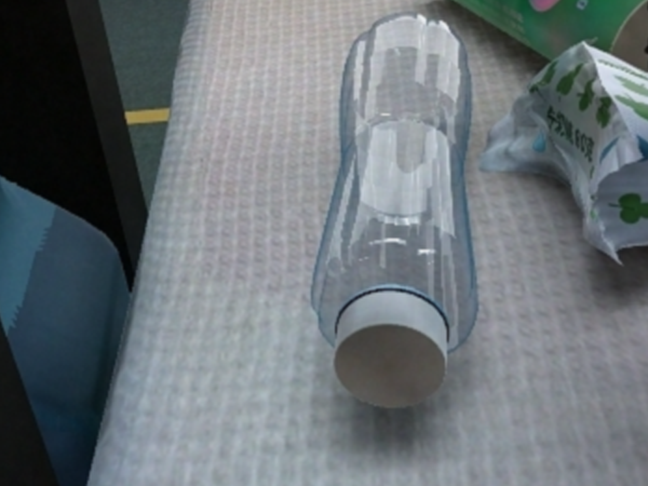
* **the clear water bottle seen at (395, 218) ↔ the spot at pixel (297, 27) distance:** 0.34 metres
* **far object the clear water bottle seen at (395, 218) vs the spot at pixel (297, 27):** the spot at pixel (297, 27)
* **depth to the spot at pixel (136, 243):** 1.04 metres
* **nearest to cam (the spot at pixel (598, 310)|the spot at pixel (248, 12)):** the spot at pixel (598, 310)
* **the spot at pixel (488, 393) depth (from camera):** 0.38 metres
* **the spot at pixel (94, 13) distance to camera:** 0.96 metres
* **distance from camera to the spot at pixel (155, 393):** 0.39 metres
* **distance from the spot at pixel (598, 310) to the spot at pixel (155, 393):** 0.18 metres
